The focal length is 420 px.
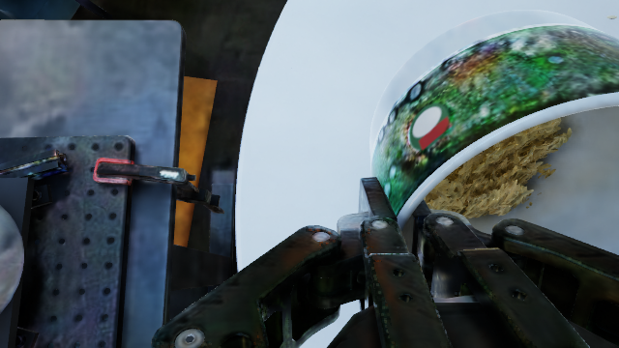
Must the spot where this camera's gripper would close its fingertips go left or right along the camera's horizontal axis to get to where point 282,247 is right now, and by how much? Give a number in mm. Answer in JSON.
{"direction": "left", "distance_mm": 37}

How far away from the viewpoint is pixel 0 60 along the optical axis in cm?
49.4

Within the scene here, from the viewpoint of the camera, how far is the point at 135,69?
495mm

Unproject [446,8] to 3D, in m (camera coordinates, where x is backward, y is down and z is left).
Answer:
(-0.326, -0.129, -0.106)

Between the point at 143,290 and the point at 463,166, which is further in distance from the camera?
the point at 143,290

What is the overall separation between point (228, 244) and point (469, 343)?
122.7 centimetres

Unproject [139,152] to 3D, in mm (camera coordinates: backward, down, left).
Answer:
(-472, -24, 191)

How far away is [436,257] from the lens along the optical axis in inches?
4.63

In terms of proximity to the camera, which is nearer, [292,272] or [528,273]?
[292,272]

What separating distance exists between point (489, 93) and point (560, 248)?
1.89 inches

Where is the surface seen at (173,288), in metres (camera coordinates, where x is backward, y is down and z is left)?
(-0.694, 0.189, 0.225)

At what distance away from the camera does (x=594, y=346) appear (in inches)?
3.27

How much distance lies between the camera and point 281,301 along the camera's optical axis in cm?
10.2

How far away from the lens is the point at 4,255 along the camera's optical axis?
38.4 centimetres

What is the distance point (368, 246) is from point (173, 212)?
15.43 inches

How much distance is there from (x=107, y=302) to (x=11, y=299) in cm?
8.3

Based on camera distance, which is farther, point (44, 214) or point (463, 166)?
point (44, 214)

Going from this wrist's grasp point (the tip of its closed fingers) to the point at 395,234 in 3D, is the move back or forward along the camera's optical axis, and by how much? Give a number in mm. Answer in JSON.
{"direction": "back", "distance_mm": 52}

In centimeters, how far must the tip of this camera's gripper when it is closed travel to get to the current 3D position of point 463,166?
6.4

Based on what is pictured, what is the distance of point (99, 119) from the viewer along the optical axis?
18.88 inches

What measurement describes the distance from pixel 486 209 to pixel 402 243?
12.9 centimetres

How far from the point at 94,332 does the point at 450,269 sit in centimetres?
41.6

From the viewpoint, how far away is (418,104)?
14.7 cm

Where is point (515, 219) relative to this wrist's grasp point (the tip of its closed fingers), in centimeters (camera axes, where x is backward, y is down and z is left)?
(4.5, 0.4, -3.2)

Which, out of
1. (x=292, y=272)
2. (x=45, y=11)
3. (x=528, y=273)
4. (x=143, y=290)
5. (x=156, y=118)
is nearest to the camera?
(x=292, y=272)

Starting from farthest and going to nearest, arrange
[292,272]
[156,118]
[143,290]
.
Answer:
[156,118] → [143,290] → [292,272]

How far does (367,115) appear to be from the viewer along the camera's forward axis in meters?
0.305
